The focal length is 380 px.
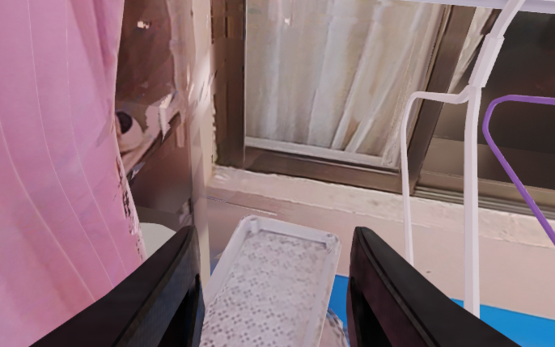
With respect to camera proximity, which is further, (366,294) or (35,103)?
(35,103)

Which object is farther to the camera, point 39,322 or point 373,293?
point 39,322

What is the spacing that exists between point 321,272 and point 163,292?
0.682m

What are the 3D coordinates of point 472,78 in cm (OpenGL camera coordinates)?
(9.8, 4.8, -19.5)

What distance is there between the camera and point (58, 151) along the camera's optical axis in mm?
385

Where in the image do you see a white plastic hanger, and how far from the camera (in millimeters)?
(469, 304), 154 millimeters

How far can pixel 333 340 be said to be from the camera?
0.735m

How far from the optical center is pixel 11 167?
0.320m

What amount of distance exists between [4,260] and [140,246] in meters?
0.261

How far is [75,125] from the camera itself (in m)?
0.412

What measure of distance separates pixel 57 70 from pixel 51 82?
1.3 centimetres

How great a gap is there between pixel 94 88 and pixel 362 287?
0.413 meters

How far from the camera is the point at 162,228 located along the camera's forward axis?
0.874 metres

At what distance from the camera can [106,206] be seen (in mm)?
511

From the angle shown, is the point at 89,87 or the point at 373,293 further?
the point at 89,87

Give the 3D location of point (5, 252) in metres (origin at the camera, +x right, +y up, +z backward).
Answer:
(-0.255, -0.073, -0.357)

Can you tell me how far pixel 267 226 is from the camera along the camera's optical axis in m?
0.759

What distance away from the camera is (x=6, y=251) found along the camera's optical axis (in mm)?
358
